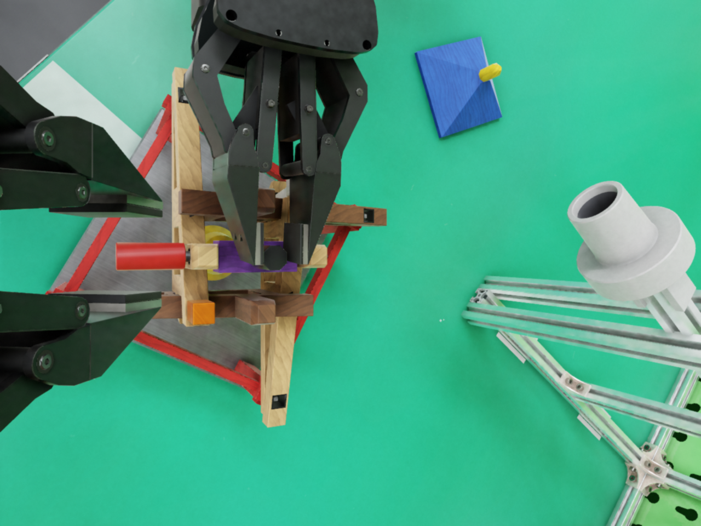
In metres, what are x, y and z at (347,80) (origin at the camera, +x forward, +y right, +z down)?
(0.245, -0.002, -0.091)

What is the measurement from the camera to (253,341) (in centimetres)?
45.4

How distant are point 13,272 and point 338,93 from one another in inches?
11.76

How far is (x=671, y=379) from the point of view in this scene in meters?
0.760

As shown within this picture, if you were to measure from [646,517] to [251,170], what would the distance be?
76.3cm

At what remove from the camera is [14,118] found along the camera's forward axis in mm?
101

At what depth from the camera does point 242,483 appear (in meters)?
0.463

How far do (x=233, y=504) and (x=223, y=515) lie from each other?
12 mm

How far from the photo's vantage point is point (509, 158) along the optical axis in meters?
0.603

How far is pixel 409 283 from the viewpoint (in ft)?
1.778

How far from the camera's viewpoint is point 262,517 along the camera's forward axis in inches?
18.58

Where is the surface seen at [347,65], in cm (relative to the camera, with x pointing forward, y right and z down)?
(24.4, -0.2, -9.9)

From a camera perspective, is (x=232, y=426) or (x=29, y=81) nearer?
(x=29, y=81)

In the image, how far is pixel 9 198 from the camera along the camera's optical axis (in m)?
0.096

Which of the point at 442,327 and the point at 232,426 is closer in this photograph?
the point at 232,426

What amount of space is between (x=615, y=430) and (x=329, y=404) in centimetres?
43.0

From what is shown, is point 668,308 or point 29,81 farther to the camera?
point 29,81
